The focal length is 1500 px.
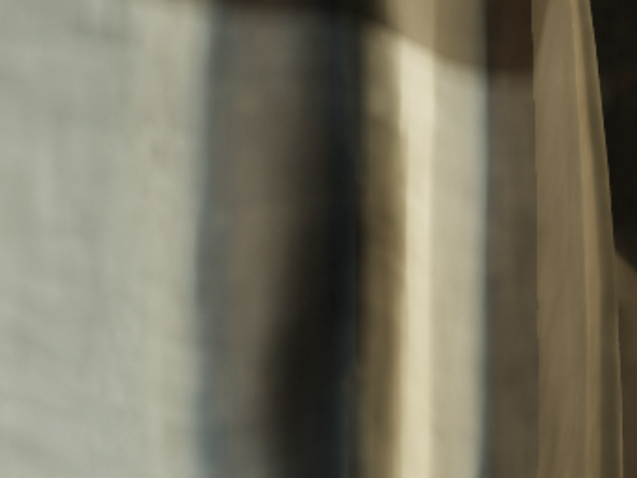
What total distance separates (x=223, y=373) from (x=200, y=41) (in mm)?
19

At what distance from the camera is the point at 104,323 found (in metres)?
0.086

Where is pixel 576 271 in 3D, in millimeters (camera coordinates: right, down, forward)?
(15, 2, 88)

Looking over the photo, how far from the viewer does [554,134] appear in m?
0.080

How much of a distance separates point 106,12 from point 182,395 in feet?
0.072

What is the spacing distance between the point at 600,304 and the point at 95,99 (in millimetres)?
38

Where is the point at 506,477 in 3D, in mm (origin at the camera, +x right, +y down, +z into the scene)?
(10, 13, 81)

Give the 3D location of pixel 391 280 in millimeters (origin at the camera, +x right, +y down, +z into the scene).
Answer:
(4, 2, 86)

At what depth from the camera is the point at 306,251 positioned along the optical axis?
8.6cm

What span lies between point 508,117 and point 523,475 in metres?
0.020

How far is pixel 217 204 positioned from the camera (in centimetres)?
8.1

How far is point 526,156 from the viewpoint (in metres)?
0.076

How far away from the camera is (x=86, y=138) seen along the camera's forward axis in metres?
0.082

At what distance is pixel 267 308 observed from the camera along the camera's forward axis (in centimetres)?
8.5

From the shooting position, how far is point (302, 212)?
8.5cm

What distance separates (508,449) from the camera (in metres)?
0.080

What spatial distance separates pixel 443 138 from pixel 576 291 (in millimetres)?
16
